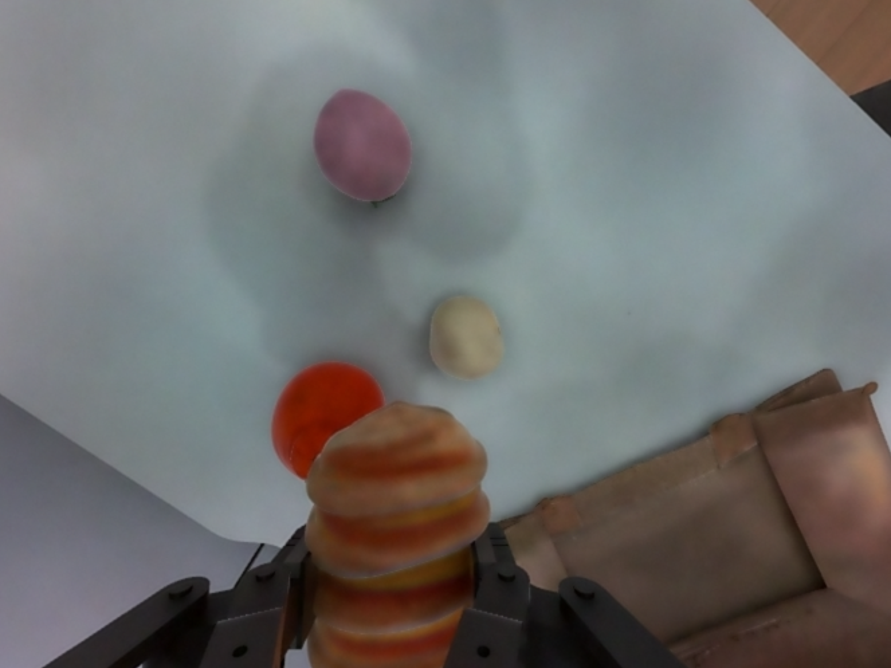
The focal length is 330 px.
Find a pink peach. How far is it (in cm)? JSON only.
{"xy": [361, 156], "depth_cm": 19.9}
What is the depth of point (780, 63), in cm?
24.4
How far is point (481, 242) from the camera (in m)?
0.261
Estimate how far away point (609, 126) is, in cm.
25.0
